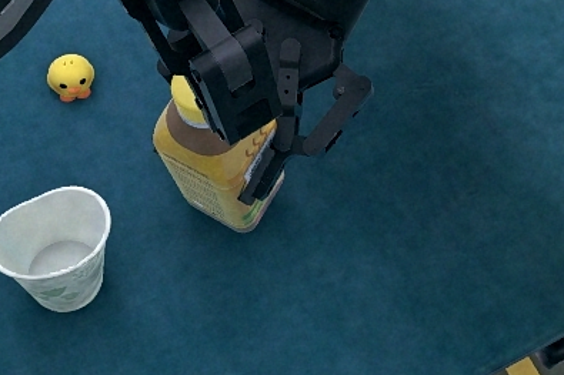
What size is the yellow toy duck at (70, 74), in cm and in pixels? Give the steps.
Real size: about 3.7 cm
Opposite edges: (70, 54), (70, 101)
Apparent size = 101 - 54 = 47 px
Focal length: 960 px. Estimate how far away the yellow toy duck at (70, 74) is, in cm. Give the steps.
Depth = focal length * real size / apparent size = 960 * 3.7 / 47 = 75.6 cm
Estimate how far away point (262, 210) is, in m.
0.672
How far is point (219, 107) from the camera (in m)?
0.336
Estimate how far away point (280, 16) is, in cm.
59.7
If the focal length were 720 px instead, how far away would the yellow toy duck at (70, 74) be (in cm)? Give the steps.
Depth = focal length * real size / apparent size = 720 * 3.7 / 47 = 56.7 cm
